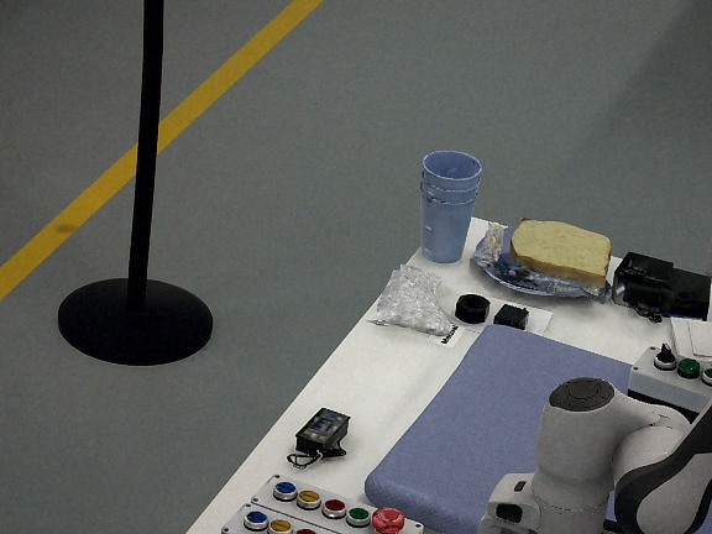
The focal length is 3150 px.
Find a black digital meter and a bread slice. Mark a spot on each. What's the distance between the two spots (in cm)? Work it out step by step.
Black digital meter: pixel (315, 438), depth ~ 401.6 cm
Bread slice: pixel (556, 245), depth ~ 443.0 cm
Difference across the image ~ 40.4 cm
Depth difference = 443.0 - 401.6 = 41.4 cm
Straight-line distance = sqrt(difference across the image**2 + depth difference**2) = sqrt(40.4**2 + 41.4**2) = 57.8 cm
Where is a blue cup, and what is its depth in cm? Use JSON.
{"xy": [457, 172], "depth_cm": 446.9}
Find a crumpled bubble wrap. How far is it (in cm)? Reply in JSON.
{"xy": [414, 296], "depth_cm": 432.5}
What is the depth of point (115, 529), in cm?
515.2
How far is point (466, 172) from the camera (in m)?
4.462
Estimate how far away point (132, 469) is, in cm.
530.5
